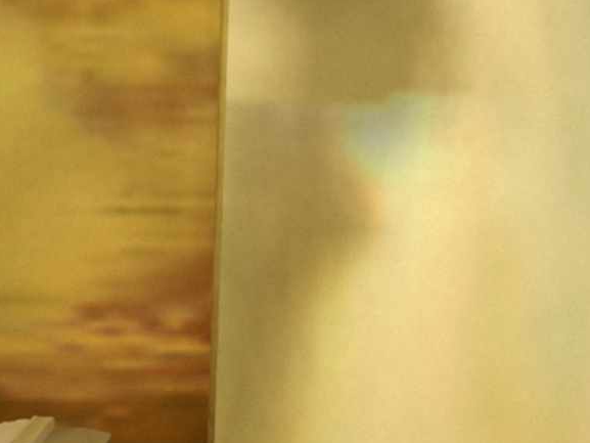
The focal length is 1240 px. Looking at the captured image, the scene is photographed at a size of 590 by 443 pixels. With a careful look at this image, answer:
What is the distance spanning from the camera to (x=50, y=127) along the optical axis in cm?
122.3

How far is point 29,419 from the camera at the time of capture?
4.094ft

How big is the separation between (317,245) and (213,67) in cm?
88.4

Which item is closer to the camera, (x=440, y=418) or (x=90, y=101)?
(x=440, y=418)

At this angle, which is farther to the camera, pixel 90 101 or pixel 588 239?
pixel 90 101

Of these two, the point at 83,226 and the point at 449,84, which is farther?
the point at 83,226

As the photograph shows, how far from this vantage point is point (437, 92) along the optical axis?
0.345m

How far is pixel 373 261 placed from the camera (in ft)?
1.145

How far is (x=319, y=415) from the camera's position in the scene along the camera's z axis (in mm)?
353

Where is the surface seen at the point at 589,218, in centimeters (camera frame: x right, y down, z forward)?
(8.2, -0.1, 34.7)

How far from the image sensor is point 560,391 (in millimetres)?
351

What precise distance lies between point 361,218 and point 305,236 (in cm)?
1.7

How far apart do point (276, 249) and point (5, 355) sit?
0.947m

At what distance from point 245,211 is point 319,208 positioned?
2.1 centimetres

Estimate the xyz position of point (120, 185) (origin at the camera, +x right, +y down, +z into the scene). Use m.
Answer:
(-0.173, -0.035, 1.227)

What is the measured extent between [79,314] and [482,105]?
94.1 centimetres

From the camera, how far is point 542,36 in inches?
13.49

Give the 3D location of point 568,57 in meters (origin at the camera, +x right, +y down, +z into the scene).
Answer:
(0.076, -0.045, 0.343)

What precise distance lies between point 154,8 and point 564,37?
90.8 cm

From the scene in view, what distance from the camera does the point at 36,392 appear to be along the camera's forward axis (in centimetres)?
124.6

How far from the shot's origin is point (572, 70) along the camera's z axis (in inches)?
13.51
